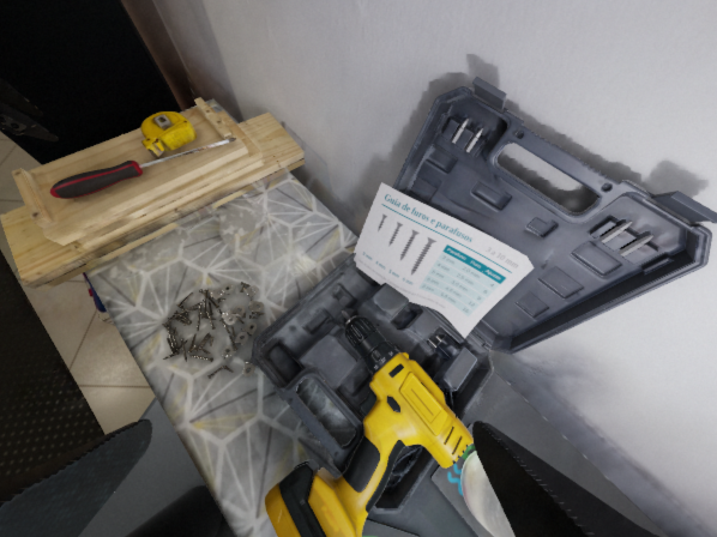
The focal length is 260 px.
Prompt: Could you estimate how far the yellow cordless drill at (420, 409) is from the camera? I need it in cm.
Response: about 28.4cm

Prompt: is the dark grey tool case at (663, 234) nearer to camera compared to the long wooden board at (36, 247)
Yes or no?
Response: yes

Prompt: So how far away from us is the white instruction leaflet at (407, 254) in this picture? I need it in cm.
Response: about 36.2cm

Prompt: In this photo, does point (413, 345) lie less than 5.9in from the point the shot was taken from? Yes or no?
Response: no

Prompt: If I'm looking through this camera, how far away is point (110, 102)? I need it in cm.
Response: about 52.5cm

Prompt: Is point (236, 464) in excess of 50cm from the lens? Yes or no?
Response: no

